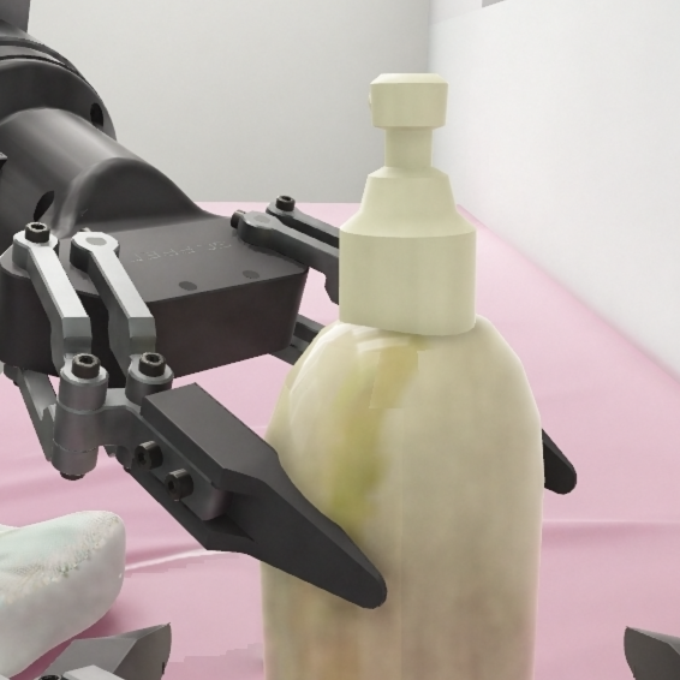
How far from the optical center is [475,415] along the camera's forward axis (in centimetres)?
17.8

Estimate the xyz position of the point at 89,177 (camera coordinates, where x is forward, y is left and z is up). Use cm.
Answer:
(24.7, 6.5, 4.2)

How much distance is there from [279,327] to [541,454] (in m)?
0.086

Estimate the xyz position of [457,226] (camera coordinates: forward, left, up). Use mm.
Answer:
(182, -23, 22)

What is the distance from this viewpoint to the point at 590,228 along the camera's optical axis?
142.8cm

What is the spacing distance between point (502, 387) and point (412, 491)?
1.17 inches

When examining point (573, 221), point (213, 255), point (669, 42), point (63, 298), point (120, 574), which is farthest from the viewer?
point (573, 221)

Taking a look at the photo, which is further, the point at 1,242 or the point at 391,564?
the point at 1,242

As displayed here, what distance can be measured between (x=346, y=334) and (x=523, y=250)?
1.719 m

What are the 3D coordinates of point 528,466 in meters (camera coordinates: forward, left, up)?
(0.190, -0.038, -0.026)

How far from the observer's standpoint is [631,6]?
125.6 centimetres

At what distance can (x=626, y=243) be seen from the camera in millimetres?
1270

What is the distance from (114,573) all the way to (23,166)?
392mm

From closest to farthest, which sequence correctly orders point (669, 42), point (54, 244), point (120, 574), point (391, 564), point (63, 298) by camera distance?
point (391, 564) < point (63, 298) < point (54, 244) < point (120, 574) < point (669, 42)

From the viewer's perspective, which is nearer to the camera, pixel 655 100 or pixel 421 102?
pixel 421 102

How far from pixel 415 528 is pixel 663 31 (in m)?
1.120

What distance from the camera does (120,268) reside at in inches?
8.41

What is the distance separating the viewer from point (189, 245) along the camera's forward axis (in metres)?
0.248

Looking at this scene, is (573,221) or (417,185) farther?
(573,221)

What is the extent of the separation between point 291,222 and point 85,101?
0.077 metres

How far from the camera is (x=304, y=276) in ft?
0.828

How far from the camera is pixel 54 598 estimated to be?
0.561 m

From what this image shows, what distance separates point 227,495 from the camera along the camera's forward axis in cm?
18.0
